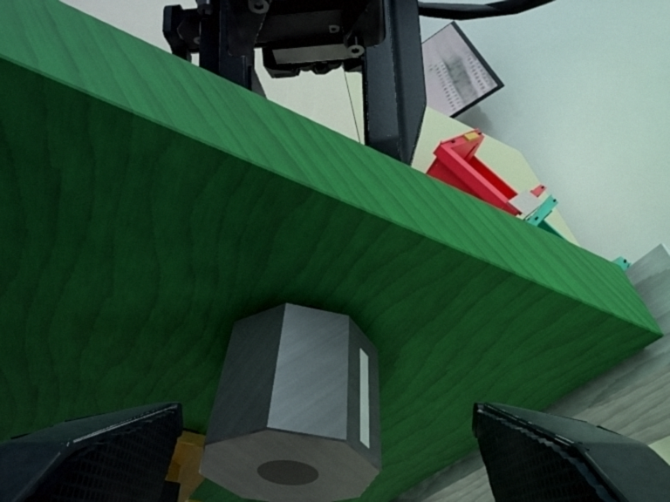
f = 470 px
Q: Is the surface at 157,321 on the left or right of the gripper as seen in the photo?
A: From what I can see, left.
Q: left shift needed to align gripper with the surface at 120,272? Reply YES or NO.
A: YES.
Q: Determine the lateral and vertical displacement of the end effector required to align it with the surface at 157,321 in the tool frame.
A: Shift 33 mm to the left and 11 mm up.
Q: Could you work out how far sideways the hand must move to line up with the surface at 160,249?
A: About 28 mm to the left.
